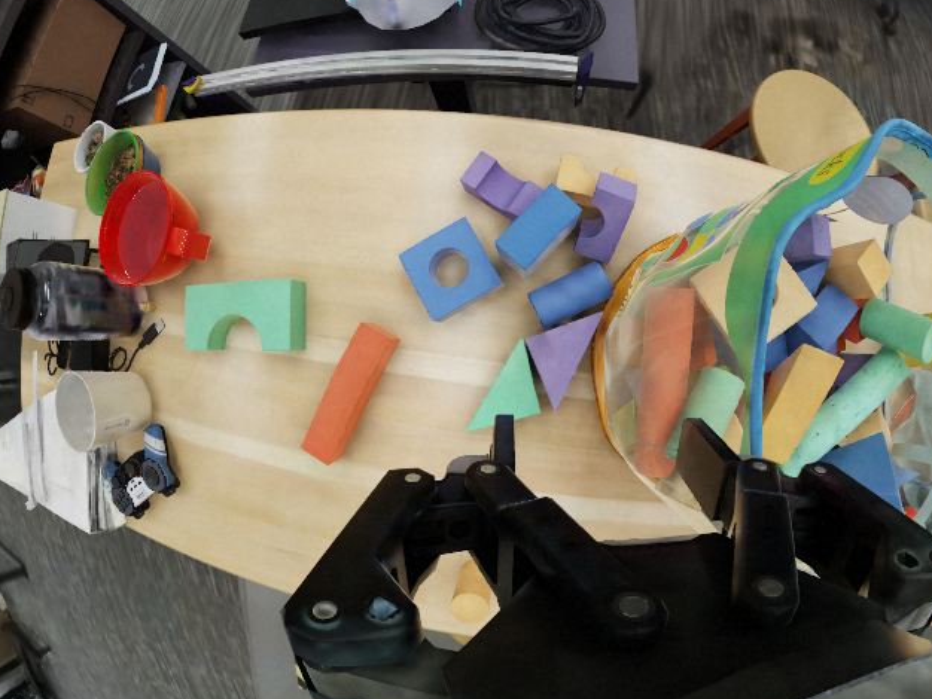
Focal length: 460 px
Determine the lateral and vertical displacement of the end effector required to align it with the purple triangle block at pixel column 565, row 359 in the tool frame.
1.8 cm to the right / 4.8 cm down.
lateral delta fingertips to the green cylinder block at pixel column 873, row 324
28.4 cm to the right.
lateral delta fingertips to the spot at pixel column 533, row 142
0.8 cm to the left.
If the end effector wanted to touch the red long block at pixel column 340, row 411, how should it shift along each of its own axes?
20.3 cm to the left / 10.0 cm down / 25.5 cm forward.
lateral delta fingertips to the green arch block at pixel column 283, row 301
26.8 cm to the left.
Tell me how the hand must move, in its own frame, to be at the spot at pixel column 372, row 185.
18.3 cm to the left / 12.4 cm up / 34.6 cm forward.
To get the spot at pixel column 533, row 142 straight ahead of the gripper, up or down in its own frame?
Up.
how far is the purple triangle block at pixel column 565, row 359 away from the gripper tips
Around 26.5 cm.
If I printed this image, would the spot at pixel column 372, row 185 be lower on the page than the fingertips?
No.
